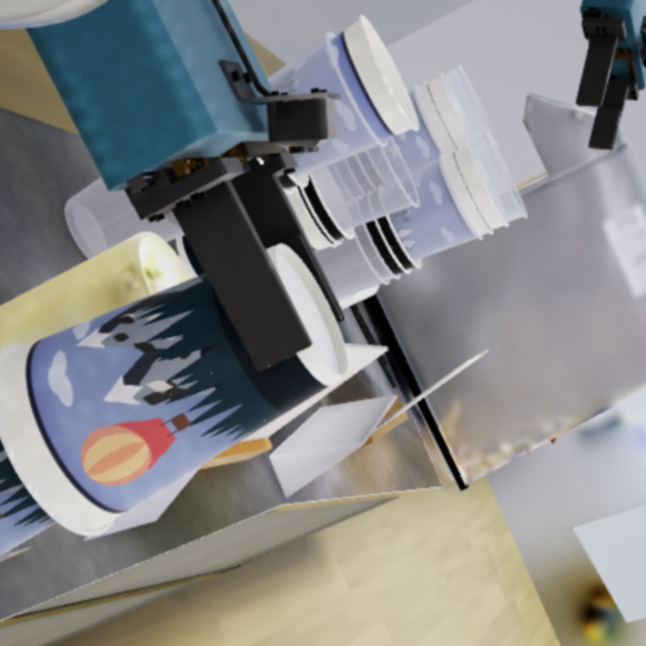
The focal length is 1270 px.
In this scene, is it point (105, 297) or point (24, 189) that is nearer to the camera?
point (105, 297)

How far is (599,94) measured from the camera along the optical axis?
1168mm

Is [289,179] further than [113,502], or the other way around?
[289,179]

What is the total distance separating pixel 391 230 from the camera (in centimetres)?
120.3

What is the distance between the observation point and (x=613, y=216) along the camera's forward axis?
1.695 metres

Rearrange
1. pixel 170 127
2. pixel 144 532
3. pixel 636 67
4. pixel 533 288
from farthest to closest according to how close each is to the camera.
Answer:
pixel 533 288 → pixel 636 67 → pixel 144 532 → pixel 170 127

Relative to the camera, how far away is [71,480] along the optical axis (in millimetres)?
507

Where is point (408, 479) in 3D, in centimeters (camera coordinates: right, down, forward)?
(10.5, 19.3, 156.6)

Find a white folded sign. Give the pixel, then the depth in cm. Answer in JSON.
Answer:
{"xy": [299, 452], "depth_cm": 113.4}

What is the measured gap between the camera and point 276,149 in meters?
0.552

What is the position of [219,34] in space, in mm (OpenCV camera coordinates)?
(-43, -119, 523)

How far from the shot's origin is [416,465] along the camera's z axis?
5.373 ft

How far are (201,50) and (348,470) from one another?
905mm

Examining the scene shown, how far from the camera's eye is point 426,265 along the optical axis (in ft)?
5.744

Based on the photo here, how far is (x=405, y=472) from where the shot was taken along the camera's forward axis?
156.8 centimetres

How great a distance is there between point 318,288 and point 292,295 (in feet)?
0.095

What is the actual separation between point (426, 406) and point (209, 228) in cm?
134.6

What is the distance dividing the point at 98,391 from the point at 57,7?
30.1 centimetres
